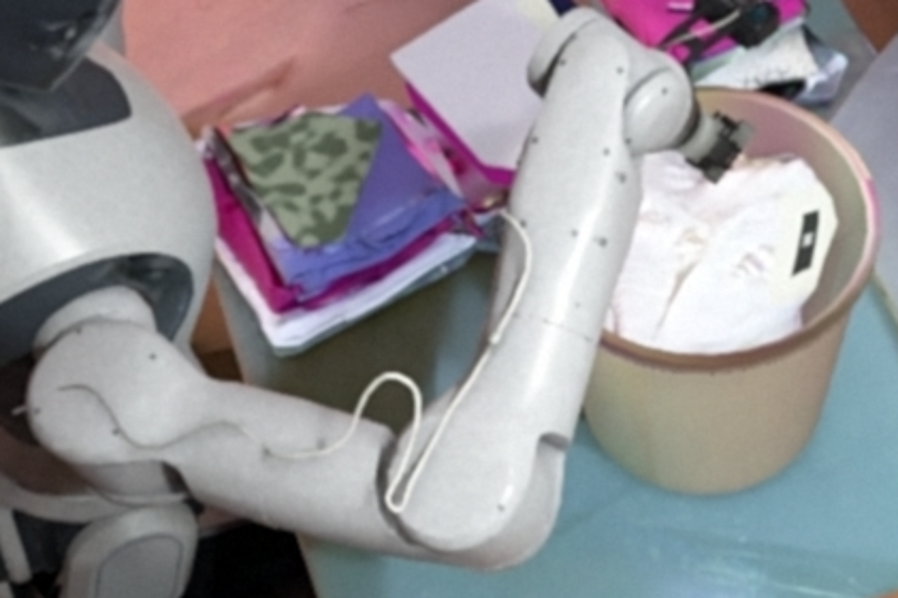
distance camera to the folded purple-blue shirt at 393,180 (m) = 1.7
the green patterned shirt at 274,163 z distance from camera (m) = 1.7
